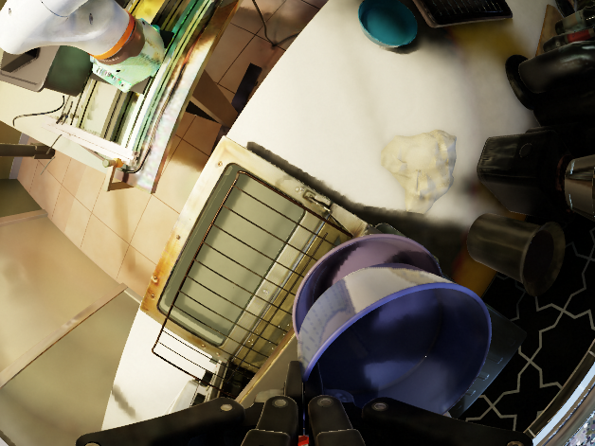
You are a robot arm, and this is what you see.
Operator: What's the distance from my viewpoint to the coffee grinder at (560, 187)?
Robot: Roughly 0.289 metres.
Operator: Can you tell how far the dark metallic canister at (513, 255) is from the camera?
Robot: That's 0.340 metres.
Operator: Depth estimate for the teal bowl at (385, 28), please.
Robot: It's roughly 0.404 metres from the lens.
